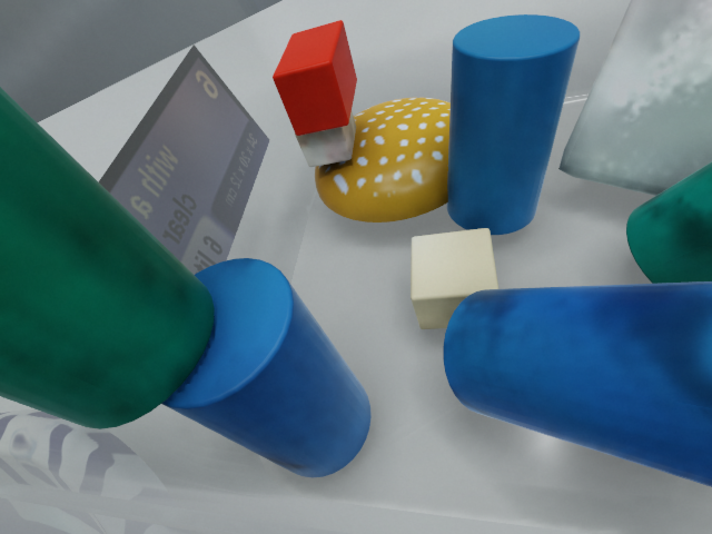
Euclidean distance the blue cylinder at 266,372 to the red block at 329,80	85mm
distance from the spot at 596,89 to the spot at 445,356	89mm
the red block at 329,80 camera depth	110mm
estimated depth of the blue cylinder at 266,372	60mm
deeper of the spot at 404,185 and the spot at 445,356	the spot at 404,185
